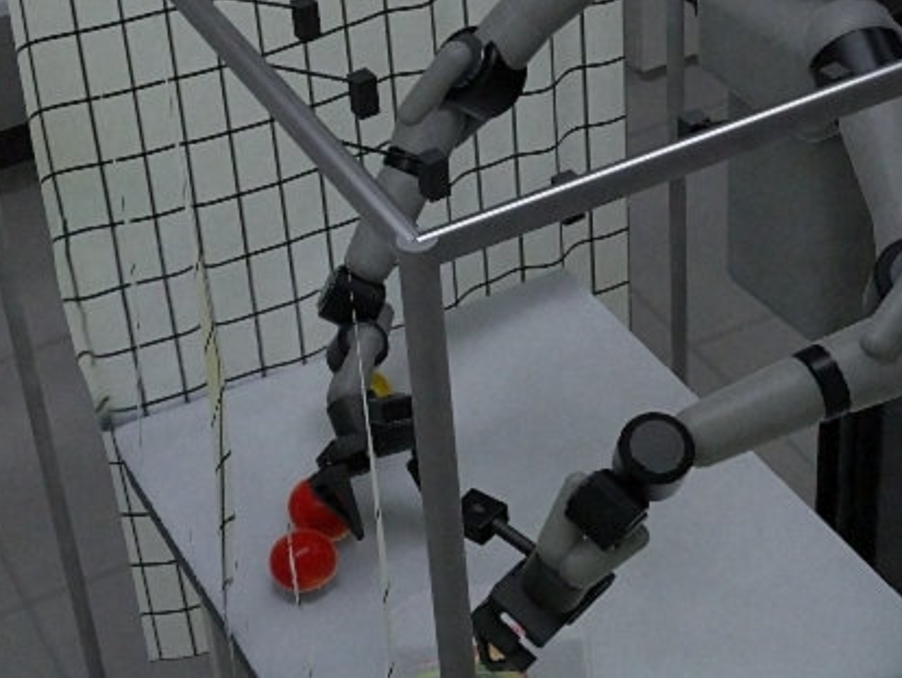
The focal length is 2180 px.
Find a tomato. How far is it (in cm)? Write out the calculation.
Pixel: (319, 552)
Opposite edges: (272, 575), (334, 545)
Size in the image = √((334 − 272)² + (575 − 545)²) = 69 px
Actual size ≈ 7.3 cm
Distance from the camera = focal length × actual size / size in the image = 2180 × 7.3 / 69 = 230.6 cm
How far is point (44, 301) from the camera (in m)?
4.041
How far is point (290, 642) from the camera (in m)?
2.256
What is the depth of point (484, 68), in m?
2.329
